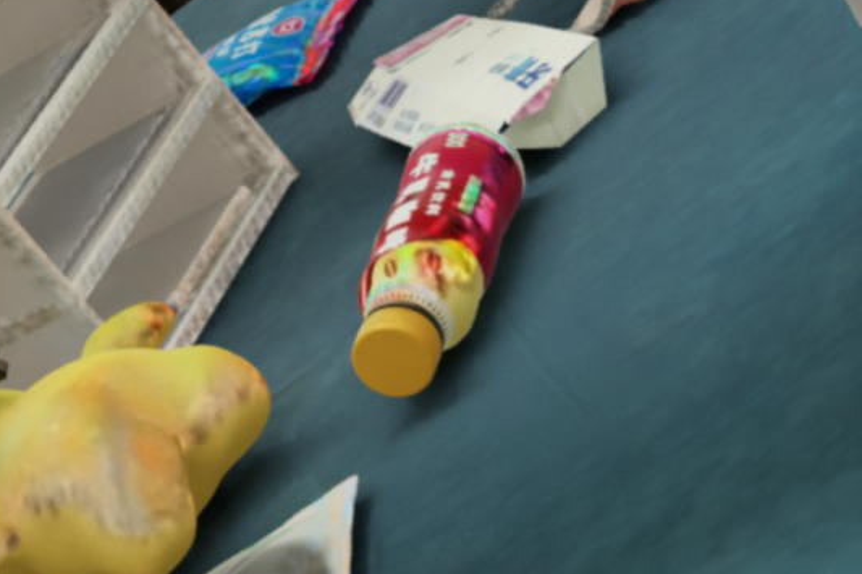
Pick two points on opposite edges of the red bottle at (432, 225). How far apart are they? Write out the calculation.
Physical span: about 5.3 cm
Endpoints: (389, 208), (499, 252)
Apparent span = sqrt((499 - 389)^2 + (252 - 208)^2) = 118 px
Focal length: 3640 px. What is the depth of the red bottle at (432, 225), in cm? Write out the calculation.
Distance = focal length * physical span / apparent span = 3640 * 5.3 / 118 = 163.5 cm
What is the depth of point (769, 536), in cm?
126.7
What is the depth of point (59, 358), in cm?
181.0
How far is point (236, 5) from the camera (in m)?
2.337
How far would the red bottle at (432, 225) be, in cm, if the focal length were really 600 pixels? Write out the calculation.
Distance = focal length * physical span / apparent span = 600 * 5.3 / 118 = 26.9 cm
